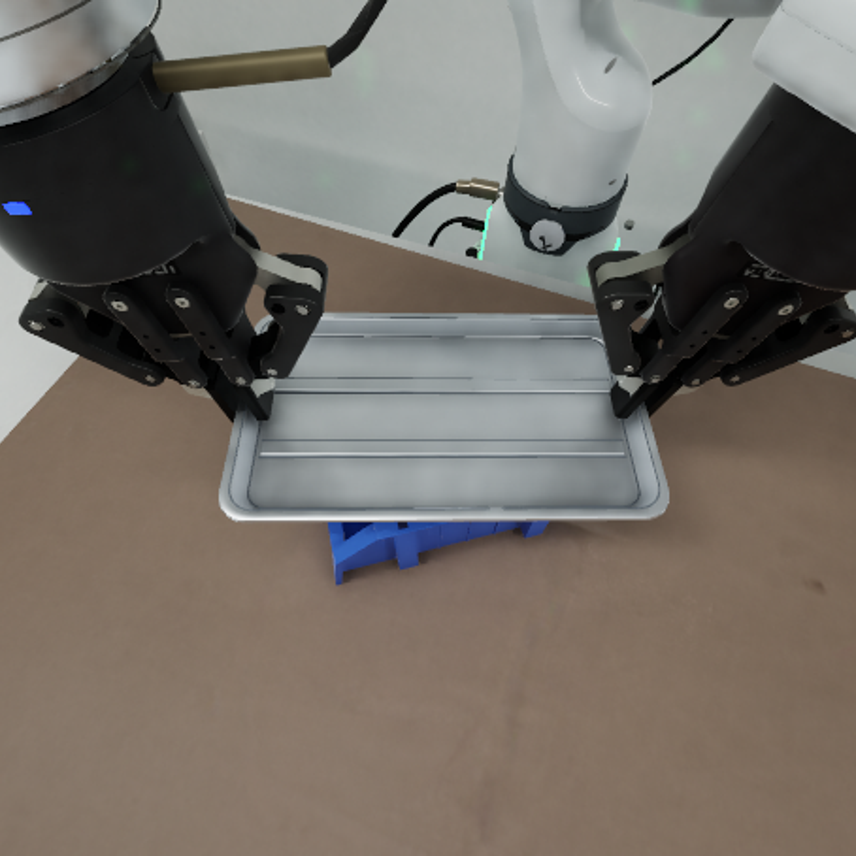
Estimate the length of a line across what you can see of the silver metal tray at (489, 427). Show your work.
Physical size ≈ 23.5 cm
Edge pixels: (235, 417), (648, 417)
Apparent size = 648 − 235 = 413 px
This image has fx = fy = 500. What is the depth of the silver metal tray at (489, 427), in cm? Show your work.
Depth = focal length × physical size ÷ apparent size = 500 × 23.5 ÷ 413 = 28.5 cm
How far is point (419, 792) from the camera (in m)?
0.285
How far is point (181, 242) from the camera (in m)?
0.164
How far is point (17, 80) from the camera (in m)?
0.109
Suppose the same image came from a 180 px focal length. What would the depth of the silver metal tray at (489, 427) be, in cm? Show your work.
Depth = focal length × physical size ÷ apparent size = 180 × 23.5 ÷ 413 = 10.2 cm
